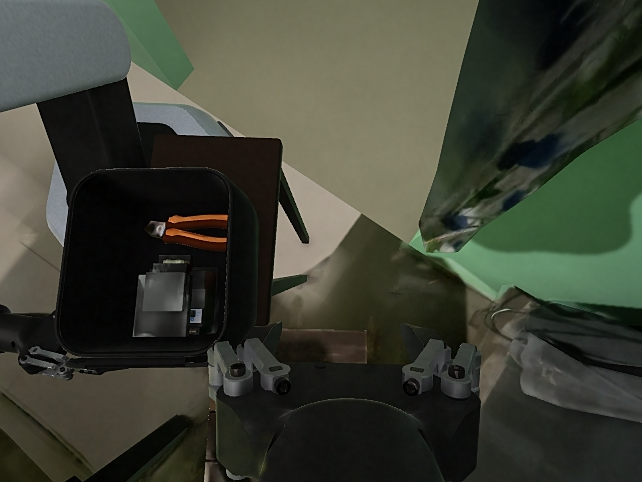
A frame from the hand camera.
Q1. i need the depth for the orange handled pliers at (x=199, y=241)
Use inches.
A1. 16.4

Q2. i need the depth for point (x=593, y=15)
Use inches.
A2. 8.6

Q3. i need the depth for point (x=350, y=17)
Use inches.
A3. 50.6

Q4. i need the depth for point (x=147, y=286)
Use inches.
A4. 13.8

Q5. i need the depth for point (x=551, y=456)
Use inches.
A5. 19.4

